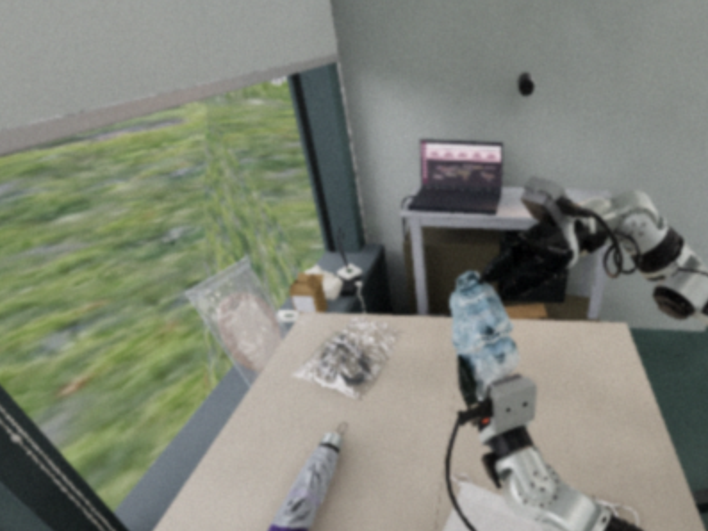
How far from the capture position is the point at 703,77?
157.8 cm

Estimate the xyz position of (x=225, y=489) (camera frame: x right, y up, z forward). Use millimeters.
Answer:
(-191, -358, 723)

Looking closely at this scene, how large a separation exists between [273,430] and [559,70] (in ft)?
5.56

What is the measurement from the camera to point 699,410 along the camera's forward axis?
1.48 meters

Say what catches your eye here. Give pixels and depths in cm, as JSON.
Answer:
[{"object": "clear zip bag", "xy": [246, 341], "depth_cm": 144.5}, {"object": "clear plastic bag", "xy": [355, 375], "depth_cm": 87.4}]

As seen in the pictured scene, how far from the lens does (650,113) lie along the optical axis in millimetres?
1689

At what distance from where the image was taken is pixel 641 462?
583mm

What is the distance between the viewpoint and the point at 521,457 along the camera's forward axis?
1.349 ft

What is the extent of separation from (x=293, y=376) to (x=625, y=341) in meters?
0.73

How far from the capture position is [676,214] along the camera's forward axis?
1783 mm

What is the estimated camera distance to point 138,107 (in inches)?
41.09

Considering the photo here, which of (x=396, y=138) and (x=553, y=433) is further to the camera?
(x=396, y=138)

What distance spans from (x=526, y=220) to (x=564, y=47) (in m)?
0.65

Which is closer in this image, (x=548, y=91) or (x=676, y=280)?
(x=676, y=280)

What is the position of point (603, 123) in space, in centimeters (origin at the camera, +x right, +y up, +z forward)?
(103.1, 57.6, 176.7)

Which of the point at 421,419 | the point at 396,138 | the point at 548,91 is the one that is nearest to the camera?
the point at 421,419

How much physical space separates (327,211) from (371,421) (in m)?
1.52

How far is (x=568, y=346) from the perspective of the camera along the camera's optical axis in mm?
886
